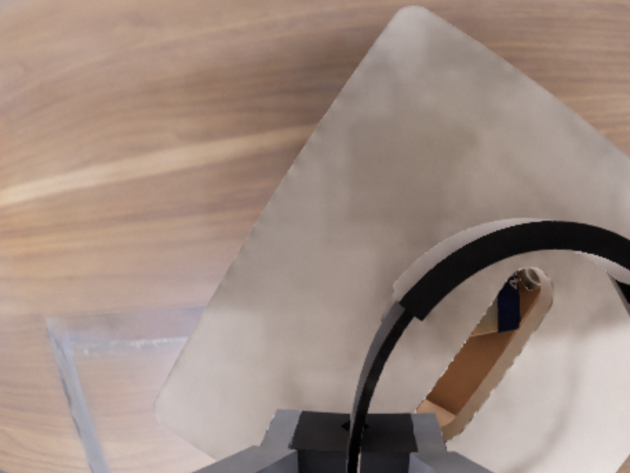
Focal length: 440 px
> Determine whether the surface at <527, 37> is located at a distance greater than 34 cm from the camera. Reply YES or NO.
NO.
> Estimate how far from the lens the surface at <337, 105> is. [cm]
11.3 cm.
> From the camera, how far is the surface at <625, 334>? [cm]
10.9 cm.
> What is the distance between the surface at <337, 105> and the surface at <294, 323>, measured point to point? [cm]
6.0 cm.
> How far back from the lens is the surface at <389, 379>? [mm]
118 mm.
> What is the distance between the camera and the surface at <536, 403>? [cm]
11.4 cm.
